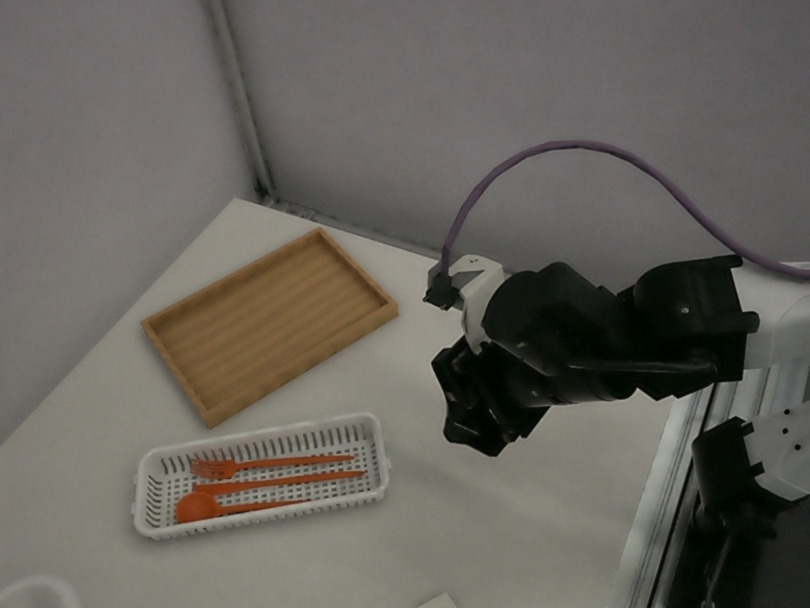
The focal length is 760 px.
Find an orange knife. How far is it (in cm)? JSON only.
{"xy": [225, 489], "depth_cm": 84.2}
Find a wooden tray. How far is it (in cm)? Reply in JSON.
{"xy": [279, 256], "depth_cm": 106.3}
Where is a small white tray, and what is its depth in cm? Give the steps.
Location: (373, 431)
Edges: (135, 497), (385, 453)
Apparent span = sqrt((385 - 135)^2 + (497 - 453)^2) = 254 px
Physical span ≈ 27.2 cm
Distance from the camera = focal length * physical span / apparent span = 760 * 27.2 / 254 = 81.4 cm
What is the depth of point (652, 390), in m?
0.53
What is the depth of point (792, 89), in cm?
74.5
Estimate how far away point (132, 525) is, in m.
0.83
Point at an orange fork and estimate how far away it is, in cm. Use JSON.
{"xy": [228, 469], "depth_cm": 85.7}
